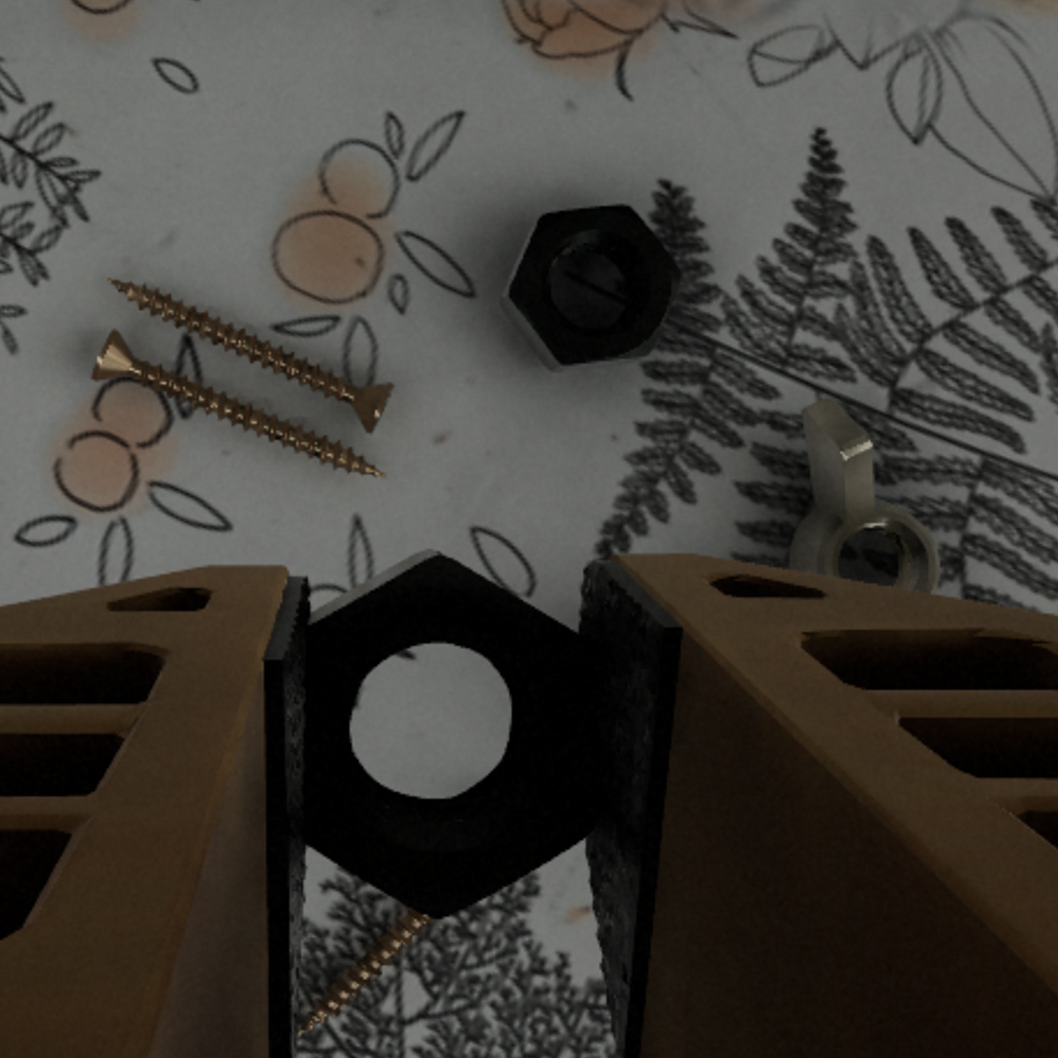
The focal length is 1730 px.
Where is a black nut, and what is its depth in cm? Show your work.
Pixel: (549, 663)
Edge pixels: (450, 558), (450, 916)
Size in the image = 916 - 558 = 358 px
Physical size ≈ 1.9 cm
Distance = focal length · physical size / size in the image = 1730 · 1.9 / 358 = 9.2 cm
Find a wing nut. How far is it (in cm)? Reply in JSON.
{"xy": [860, 505], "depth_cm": 19.0}
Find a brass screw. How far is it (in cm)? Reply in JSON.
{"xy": [112, 353], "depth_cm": 19.7}
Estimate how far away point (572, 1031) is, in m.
0.195
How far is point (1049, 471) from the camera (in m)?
0.202
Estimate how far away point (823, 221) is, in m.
0.206
